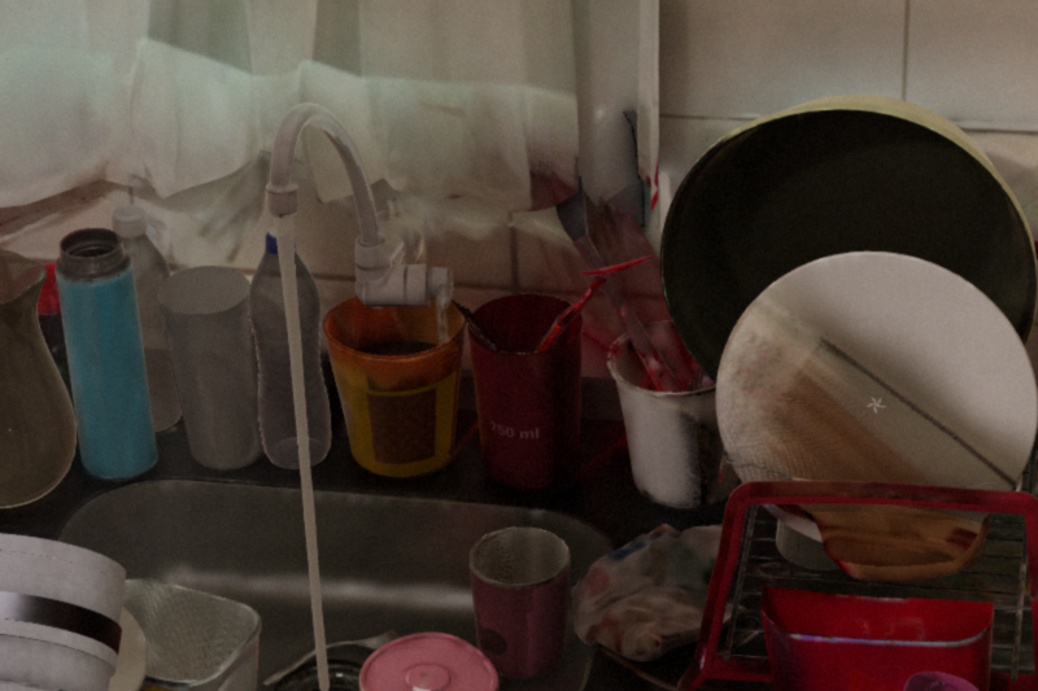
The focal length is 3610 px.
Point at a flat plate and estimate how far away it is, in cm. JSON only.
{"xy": [929, 350], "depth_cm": 263.7}
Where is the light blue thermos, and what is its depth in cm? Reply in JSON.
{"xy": [120, 392], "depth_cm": 298.3}
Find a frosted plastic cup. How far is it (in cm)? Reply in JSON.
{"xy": [222, 368], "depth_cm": 297.9}
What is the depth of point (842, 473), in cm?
269.0
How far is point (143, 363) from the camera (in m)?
2.996
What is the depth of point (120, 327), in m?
2.953
